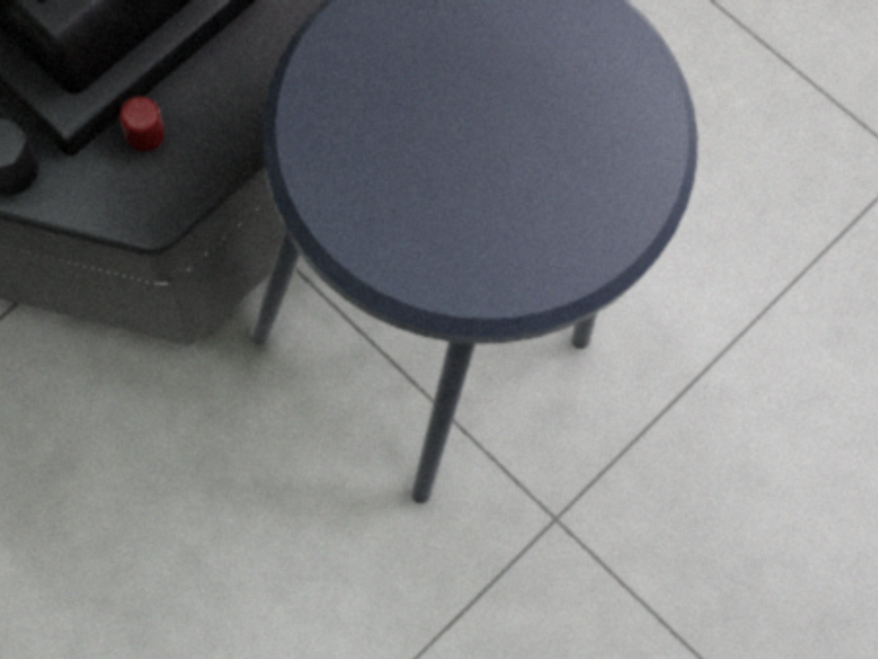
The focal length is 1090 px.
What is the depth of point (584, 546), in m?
1.172
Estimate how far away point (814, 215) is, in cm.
125.0
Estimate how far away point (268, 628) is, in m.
1.161
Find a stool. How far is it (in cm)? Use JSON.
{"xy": [531, 176], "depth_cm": 77.2}
